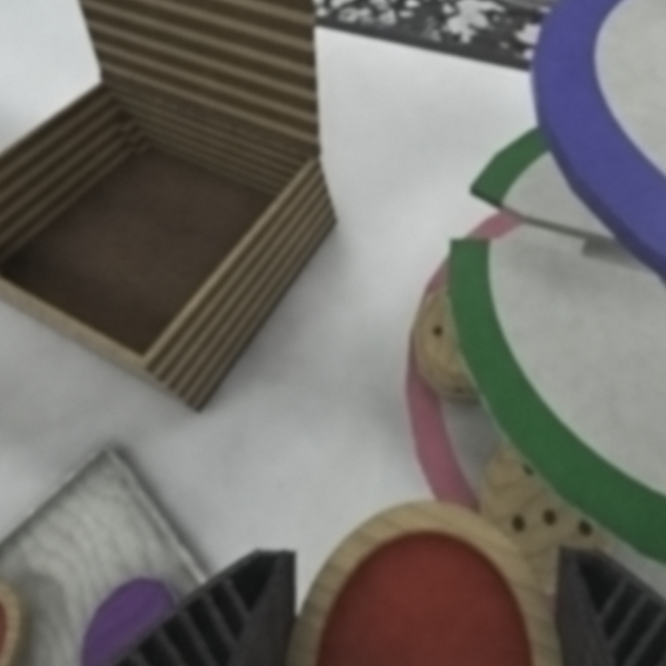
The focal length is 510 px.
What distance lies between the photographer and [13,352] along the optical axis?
403 mm

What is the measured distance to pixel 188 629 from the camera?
115mm

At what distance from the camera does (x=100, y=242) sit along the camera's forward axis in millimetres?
421

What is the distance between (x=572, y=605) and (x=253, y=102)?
30.7cm

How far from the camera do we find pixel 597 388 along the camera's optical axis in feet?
0.528

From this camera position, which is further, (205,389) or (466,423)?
(205,389)

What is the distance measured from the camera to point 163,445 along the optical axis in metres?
0.358

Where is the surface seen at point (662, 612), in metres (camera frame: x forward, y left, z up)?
(0.100, -0.059, -0.045)

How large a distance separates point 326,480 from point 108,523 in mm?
111

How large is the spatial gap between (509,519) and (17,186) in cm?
37.8

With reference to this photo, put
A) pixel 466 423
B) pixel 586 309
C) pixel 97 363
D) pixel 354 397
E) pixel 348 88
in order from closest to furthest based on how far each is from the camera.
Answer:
1. pixel 586 309
2. pixel 466 423
3. pixel 354 397
4. pixel 97 363
5. pixel 348 88

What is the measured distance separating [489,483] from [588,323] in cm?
7.7

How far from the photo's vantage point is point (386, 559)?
132 mm

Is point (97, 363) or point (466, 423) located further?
point (97, 363)

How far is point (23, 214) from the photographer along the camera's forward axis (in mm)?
413

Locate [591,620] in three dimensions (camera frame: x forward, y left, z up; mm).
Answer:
(101, -46, -45)

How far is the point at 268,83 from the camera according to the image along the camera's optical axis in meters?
0.302

